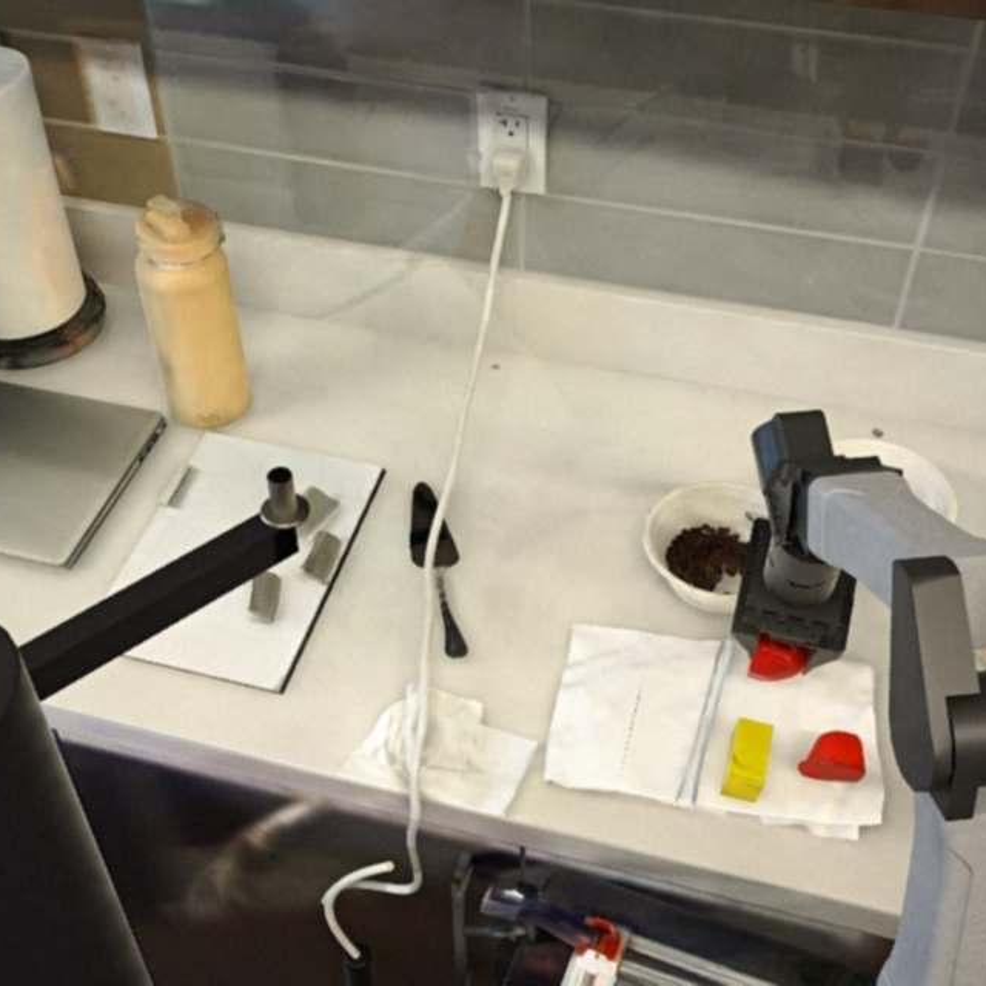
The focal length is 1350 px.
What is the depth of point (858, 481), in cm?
89.8
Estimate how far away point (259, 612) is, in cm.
125.8
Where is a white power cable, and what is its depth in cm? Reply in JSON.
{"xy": [487, 308], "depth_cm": 137.8}
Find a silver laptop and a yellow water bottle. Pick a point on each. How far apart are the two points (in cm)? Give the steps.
Silver laptop: at (76, 458), depth ≈ 140.7 cm
Yellow water bottle: at (211, 387), depth ≈ 142.0 cm
Difference in the image plane ≈ 15.7 cm
Depth difference = 142.0 - 140.7 = 1.3 cm
Total distance = √(difference in the image plane² + depth difference²) = √(15.7² + 1.3²) = 15.8 cm
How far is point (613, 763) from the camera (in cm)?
114.4
